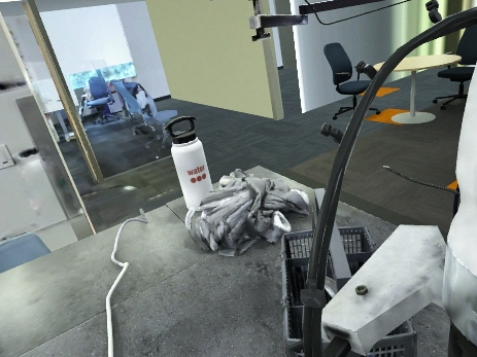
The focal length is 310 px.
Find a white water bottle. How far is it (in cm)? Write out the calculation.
Position in the image: (197, 186)
Endpoints: (179, 178), (209, 171)
Apparent span = sqrt((209 - 179)^2 + (178 - 171)^2) = 31 px
True span ≈ 8.9 cm
Depth = focal length * true span / apparent span = 310 * 8.9 / 31 = 89.0 cm
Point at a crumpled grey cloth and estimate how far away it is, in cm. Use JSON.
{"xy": [234, 209], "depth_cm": 76.1}
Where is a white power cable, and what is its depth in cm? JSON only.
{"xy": [110, 347], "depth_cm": 54.2}
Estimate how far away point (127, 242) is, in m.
0.872
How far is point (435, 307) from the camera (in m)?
0.521
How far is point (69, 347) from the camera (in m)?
0.574
